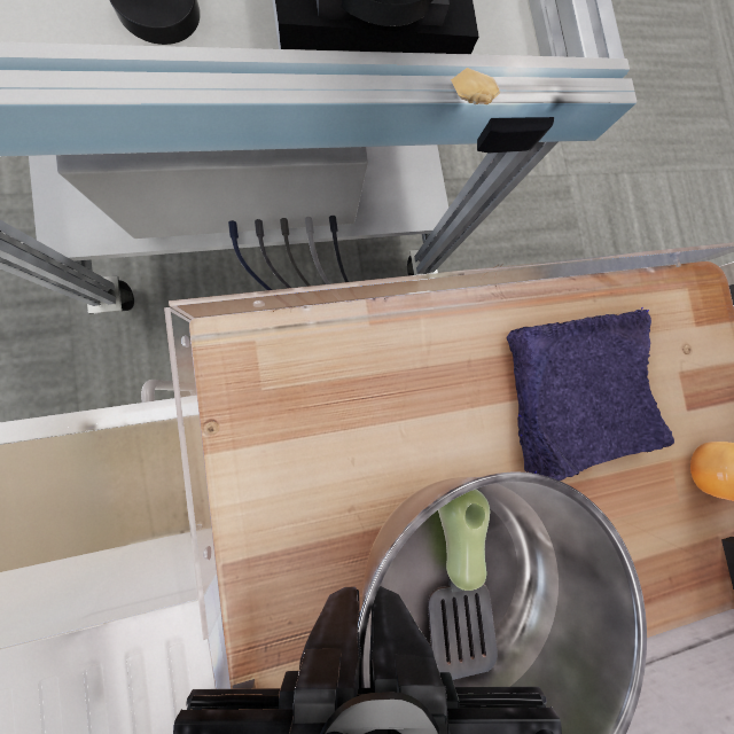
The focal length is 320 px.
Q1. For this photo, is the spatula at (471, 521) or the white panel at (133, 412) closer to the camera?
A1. the spatula

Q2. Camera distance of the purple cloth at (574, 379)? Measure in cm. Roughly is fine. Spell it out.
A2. twenty centimetres

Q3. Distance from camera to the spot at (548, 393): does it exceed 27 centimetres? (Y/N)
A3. N

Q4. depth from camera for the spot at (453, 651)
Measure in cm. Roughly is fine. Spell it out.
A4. fifteen centimetres

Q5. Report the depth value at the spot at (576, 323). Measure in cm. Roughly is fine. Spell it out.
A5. twenty centimetres

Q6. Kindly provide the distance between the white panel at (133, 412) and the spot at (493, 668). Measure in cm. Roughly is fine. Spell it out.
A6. twenty-eight centimetres

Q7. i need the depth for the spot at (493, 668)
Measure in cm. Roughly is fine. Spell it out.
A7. fifteen centimetres

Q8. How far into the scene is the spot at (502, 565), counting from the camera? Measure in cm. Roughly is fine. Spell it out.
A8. seventeen centimetres

